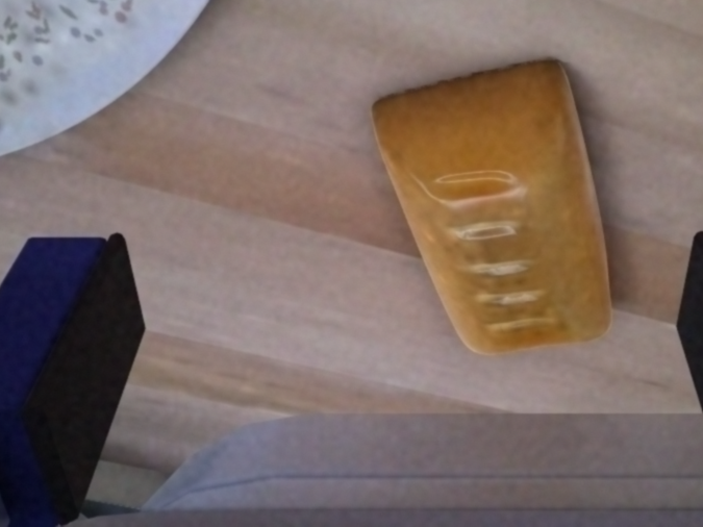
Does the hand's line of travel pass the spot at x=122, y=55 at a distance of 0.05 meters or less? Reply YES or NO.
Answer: NO
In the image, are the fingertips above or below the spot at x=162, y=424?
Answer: Above
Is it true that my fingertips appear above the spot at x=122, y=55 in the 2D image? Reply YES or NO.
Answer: NO
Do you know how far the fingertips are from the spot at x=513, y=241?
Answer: Approximately 0.116 meters
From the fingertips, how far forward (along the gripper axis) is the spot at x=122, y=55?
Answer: Approximately 0.092 meters
